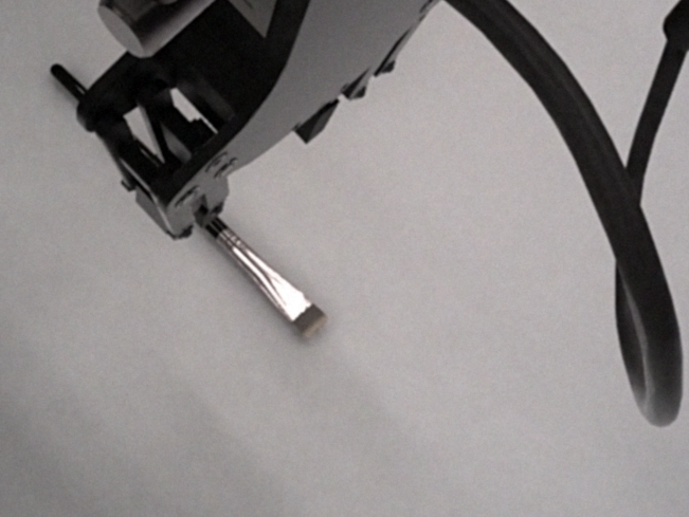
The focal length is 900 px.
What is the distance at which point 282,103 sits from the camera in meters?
0.166

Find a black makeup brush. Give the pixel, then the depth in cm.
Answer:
(303, 309), 30.7 cm

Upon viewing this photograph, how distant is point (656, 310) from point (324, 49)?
4.12 inches

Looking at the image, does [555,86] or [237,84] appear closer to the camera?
[555,86]

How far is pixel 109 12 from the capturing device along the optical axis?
110mm

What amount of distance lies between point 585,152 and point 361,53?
5.02 inches

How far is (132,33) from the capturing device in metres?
0.110

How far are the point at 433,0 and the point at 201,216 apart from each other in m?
0.081

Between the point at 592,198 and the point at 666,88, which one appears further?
the point at 666,88

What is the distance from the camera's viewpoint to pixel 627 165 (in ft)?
0.414

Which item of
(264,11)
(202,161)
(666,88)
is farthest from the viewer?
(202,161)

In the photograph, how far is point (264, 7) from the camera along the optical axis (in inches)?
5.46

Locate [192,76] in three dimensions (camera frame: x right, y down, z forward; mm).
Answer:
(-28, -33, 163)

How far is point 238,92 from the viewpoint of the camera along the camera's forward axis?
15.7cm

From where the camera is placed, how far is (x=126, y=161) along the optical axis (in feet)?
0.588

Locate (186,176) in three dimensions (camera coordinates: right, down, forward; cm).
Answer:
(-2.8, -1.5, 16.0)

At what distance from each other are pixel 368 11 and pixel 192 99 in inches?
1.81

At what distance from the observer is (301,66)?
15.4cm
